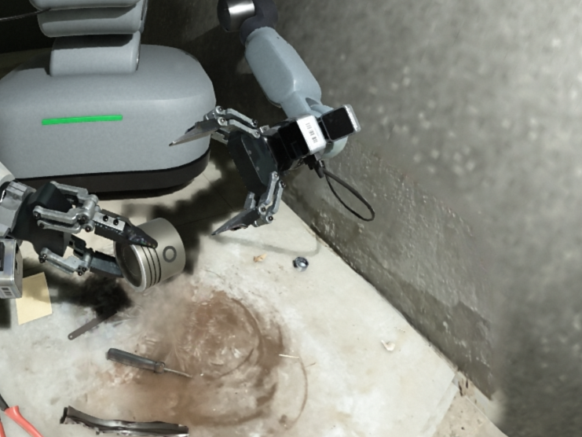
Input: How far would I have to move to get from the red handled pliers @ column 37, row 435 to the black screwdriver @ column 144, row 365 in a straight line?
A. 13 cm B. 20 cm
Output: B
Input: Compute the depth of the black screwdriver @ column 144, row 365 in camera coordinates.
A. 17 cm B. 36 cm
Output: B
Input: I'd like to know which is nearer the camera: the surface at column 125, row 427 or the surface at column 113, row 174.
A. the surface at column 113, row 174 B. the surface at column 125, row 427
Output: B
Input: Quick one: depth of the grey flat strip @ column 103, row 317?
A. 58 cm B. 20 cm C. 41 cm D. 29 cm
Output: C
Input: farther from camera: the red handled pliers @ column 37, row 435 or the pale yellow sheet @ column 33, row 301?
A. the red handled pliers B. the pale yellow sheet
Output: B
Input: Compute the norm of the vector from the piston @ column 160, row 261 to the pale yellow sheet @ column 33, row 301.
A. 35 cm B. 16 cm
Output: A
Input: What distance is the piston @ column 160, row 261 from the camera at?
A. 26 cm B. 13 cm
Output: A
